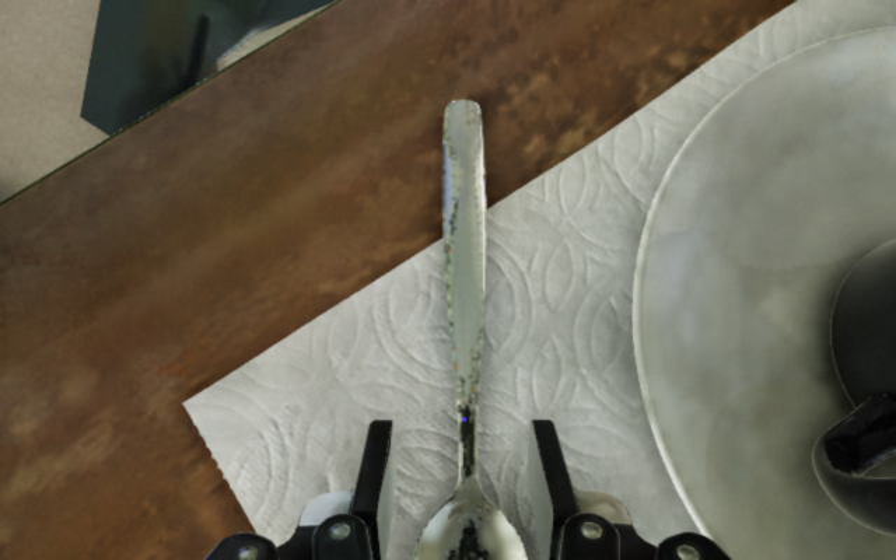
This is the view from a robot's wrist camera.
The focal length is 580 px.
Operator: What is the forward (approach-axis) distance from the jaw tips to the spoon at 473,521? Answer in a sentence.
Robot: That'd be 0.2in.
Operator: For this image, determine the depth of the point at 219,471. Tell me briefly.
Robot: 7.8in from the camera.
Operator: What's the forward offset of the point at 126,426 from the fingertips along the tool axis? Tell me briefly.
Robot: Roughly 1.1in ahead of the tips.
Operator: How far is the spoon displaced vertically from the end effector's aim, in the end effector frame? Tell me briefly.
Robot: Around 1.4in down, I think.
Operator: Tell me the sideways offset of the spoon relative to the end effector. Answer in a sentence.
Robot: It comes to 0.2in to the right.
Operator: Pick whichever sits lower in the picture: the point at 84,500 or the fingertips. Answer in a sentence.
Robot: In the picture, the point at 84,500 appears lower than the fingertips.
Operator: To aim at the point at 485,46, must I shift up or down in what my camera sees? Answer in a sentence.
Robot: Shift up.
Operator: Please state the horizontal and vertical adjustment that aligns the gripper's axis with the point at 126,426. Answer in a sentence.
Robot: The gripper should go 4.6in to the left and 0.6in down.
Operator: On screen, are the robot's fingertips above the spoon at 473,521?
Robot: Yes.
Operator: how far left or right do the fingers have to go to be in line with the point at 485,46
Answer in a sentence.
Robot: I'd say 0.4in to the right.
